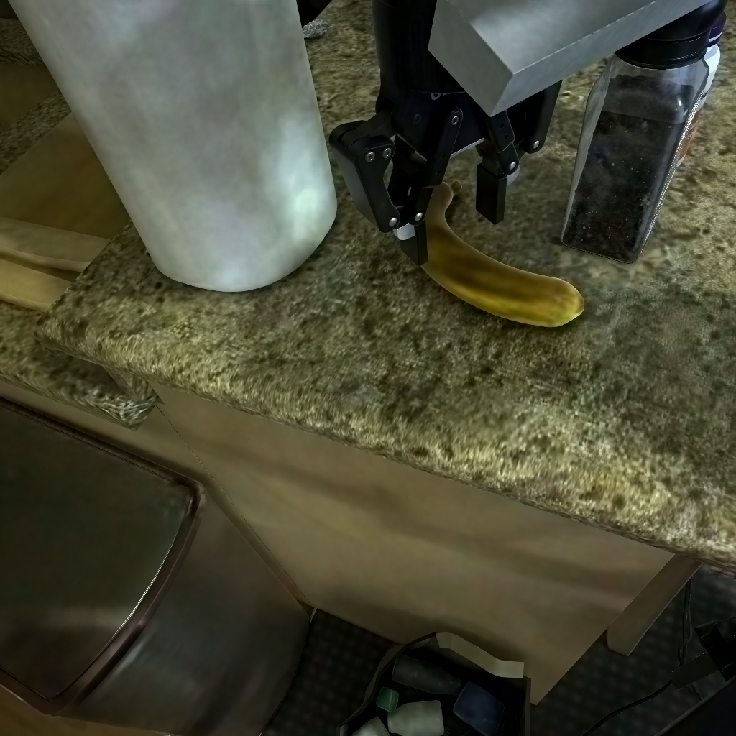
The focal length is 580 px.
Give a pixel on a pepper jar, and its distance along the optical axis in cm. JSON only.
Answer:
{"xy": [629, 177], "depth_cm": 35.2}

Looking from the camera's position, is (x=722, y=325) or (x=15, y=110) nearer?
(x=722, y=325)

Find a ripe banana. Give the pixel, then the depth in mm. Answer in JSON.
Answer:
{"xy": [504, 285], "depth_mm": 365}

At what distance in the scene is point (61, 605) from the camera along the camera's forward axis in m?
0.626

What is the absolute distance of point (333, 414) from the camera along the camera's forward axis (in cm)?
36.4

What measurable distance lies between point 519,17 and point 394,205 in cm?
14.7

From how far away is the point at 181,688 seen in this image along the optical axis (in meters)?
0.749

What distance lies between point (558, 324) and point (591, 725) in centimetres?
98.7

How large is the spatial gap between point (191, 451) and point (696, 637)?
1.024 metres

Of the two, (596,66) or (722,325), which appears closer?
(722,325)

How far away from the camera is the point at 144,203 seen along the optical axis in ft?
1.257

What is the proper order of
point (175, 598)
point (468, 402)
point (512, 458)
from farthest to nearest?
point (175, 598), point (468, 402), point (512, 458)

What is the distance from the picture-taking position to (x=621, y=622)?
3.158 ft

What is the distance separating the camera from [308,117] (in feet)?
1.263

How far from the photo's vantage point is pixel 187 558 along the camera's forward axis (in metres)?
0.669

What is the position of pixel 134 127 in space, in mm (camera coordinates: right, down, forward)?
(-132, -136, 328)

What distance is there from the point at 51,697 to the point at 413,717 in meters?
0.457

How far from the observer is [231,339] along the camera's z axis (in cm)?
40.6

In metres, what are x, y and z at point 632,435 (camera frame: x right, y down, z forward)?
(0.149, 0.038, 0.328)
